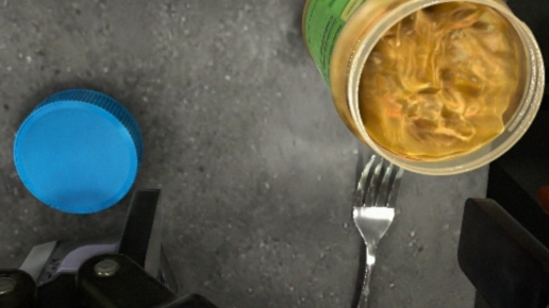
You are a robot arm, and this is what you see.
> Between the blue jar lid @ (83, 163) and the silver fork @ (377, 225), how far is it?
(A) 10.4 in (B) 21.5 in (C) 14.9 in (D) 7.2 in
(D) 7.2 in
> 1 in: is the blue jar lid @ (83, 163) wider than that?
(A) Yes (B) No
(A) Yes
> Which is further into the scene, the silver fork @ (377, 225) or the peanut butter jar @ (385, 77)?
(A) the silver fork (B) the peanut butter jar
(A) the silver fork
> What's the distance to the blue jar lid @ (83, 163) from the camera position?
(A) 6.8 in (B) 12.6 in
(B) 12.6 in
